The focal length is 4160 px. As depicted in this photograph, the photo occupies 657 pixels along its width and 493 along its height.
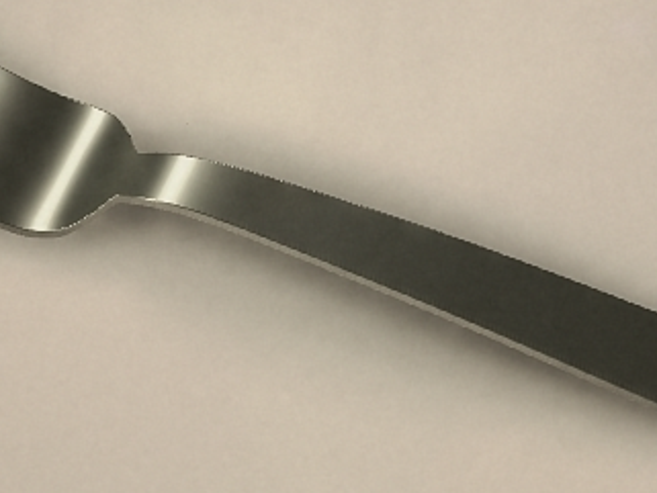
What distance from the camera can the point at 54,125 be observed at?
0.653 metres

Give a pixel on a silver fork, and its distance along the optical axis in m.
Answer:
(46,158), 0.650 m

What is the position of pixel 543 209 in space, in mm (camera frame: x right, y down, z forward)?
(33, -6, 647)

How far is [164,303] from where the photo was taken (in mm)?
640

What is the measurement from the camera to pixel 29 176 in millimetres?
648

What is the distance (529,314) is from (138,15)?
0.085 m

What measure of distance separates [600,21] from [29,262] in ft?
0.328

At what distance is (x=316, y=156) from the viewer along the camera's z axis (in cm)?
65.2

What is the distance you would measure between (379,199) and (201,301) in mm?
33

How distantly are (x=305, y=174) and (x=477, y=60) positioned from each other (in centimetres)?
3.4

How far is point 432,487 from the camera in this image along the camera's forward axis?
623 millimetres

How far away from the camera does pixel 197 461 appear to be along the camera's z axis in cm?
62.6

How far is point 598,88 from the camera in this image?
65.8cm

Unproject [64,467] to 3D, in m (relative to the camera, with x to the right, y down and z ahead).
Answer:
(-0.040, 0.033, 0.626)

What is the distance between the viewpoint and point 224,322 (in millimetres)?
638
